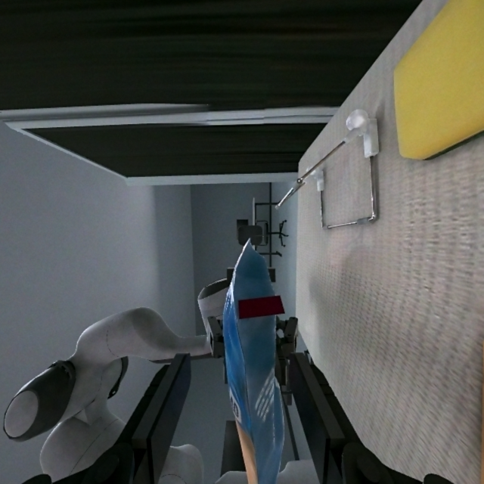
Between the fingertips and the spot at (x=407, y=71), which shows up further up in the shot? In the shot, the spot at (x=407, y=71) appears further up.
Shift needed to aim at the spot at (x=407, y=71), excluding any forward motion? Move the gripper 14.9 cm right and 21.8 cm up.
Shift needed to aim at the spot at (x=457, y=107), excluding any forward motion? Move the gripper 15.2 cm right and 16.4 cm up.
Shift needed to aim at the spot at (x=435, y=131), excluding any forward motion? Move the gripper 15.4 cm right and 15.6 cm up.
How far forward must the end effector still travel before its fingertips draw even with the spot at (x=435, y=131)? Approx. 5.1 cm.
